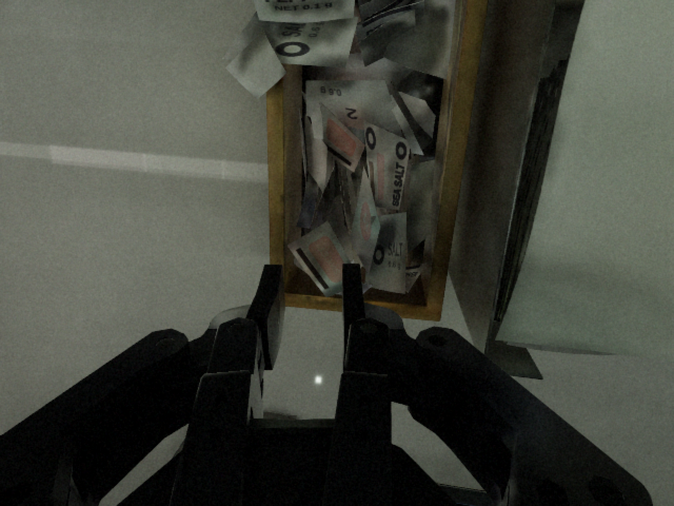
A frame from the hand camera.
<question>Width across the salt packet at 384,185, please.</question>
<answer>around 19 mm</answer>
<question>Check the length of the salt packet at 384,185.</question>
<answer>around 37 mm</answer>
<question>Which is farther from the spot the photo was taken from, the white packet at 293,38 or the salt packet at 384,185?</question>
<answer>the salt packet</answer>
